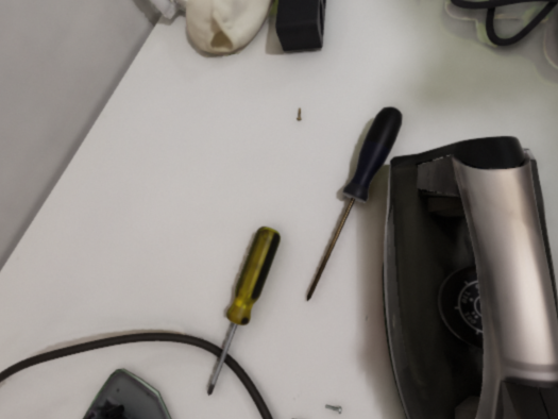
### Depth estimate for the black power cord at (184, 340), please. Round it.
31cm

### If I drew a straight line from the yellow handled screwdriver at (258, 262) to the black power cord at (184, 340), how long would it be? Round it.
10cm

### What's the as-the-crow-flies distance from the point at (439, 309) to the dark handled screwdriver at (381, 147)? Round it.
14cm

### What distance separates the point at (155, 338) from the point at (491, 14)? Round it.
43cm

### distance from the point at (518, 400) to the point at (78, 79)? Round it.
48cm

